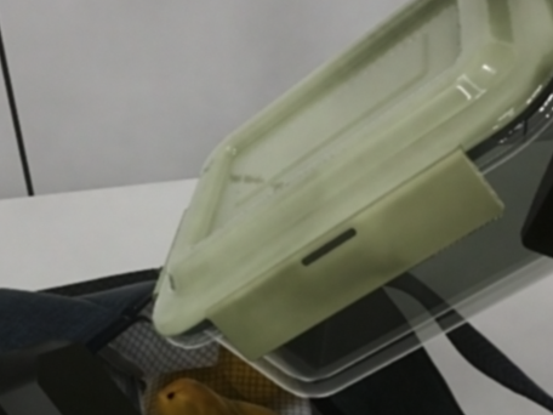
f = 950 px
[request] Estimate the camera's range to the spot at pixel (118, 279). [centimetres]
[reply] roughly 42.7 centimeters
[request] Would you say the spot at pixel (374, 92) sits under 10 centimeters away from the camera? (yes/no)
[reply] no
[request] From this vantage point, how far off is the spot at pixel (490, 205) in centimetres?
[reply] roughly 21.5 centimeters
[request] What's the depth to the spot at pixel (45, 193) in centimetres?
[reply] roughly 74.3 centimeters
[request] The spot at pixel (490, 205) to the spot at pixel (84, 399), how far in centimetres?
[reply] roughly 9.9 centimeters
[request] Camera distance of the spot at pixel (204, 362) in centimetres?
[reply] roughly 46.1 centimeters
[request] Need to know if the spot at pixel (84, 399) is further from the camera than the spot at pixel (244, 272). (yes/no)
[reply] no
